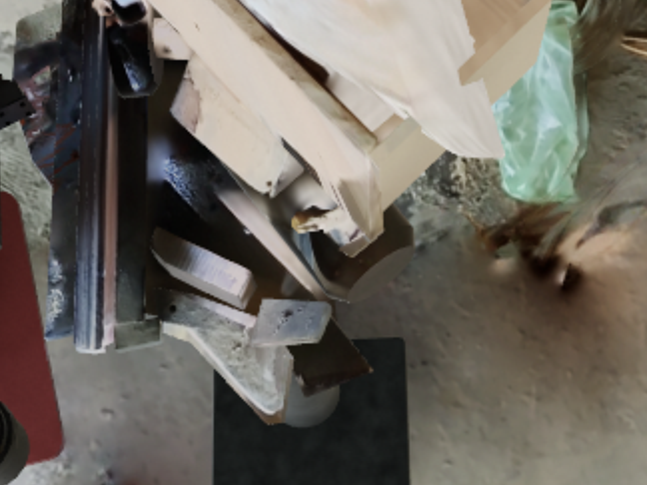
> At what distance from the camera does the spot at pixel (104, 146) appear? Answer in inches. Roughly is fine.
44 in or so.
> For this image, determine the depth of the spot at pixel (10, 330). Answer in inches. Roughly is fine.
84 in from the camera.
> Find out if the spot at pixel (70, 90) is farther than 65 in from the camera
No
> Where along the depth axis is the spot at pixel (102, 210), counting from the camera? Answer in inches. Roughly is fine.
Maybe 43 in.
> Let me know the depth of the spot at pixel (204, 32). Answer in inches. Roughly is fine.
37 in from the camera.
